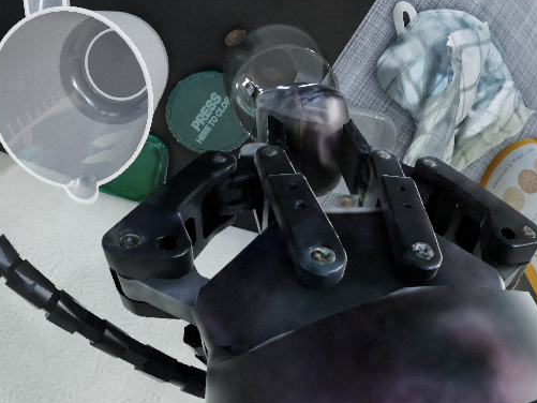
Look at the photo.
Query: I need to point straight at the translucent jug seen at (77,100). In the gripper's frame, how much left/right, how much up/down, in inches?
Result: left by 7.9, then down by 1.1
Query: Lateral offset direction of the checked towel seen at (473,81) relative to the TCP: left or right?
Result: right
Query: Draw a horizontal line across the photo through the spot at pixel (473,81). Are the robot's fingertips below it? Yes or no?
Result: yes
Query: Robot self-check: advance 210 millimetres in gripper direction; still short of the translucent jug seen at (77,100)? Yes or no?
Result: no
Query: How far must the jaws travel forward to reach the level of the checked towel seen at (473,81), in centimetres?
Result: 13.7
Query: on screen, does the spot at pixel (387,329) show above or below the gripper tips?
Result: below
